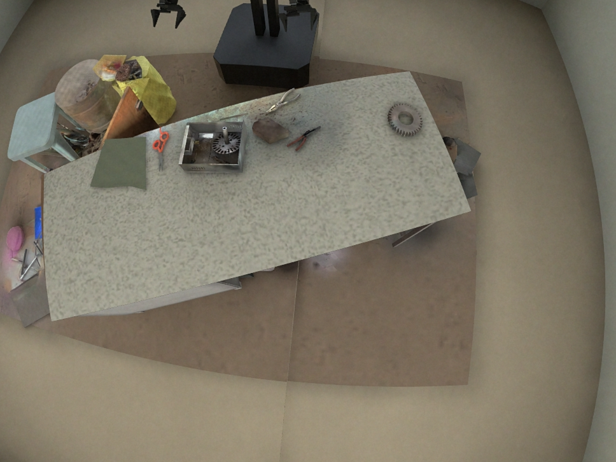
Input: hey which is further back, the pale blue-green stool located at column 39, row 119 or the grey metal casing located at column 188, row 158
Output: The pale blue-green stool.
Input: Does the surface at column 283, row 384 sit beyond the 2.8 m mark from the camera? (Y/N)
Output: N.
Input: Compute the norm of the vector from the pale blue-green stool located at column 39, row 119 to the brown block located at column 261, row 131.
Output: About 1.65 m.
